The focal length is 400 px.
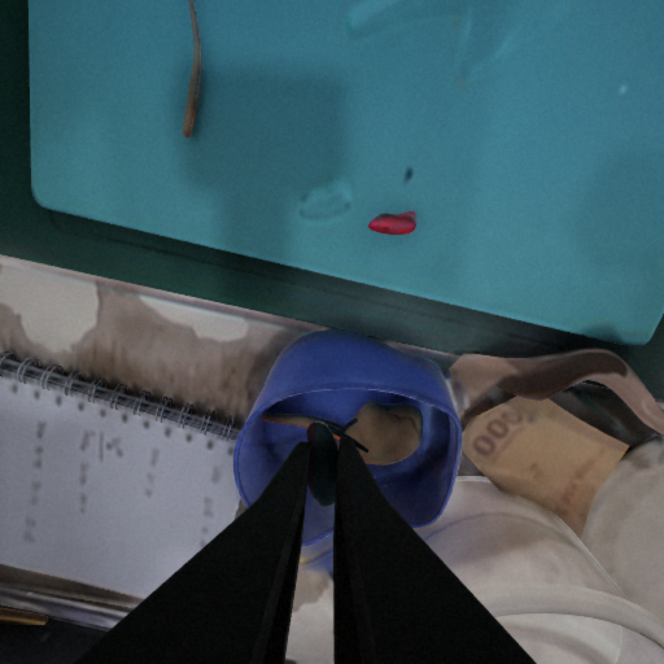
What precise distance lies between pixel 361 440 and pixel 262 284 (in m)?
0.069

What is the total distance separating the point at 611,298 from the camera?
0.433ft

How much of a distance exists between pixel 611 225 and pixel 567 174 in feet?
0.071

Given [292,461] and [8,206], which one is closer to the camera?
[292,461]

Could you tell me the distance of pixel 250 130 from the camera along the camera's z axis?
0.119 m

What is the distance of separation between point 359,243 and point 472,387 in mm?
68

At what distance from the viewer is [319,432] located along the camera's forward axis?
10.7 centimetres

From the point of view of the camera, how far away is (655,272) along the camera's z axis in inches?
5.07

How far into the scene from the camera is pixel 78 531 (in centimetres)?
17.7

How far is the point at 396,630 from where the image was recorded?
0.046 meters

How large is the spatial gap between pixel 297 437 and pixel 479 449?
0.072 metres

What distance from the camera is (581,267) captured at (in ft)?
0.423

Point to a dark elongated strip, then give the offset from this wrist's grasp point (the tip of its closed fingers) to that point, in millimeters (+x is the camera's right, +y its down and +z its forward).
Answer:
(324, 446), offset (0, -5, -6)

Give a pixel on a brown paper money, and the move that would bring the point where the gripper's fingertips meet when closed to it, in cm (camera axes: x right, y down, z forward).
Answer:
[566, 451], offset (9.5, 1.2, 4.7)

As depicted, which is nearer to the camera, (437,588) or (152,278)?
(437,588)

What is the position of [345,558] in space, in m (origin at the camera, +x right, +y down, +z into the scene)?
(0.003, 0.052, 0.092)

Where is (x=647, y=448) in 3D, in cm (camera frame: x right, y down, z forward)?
(12.6, 4.6, 16.1)

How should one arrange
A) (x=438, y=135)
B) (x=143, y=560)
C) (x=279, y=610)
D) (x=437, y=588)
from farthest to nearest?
1. (x=143, y=560)
2. (x=438, y=135)
3. (x=279, y=610)
4. (x=437, y=588)

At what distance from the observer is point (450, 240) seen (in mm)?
127
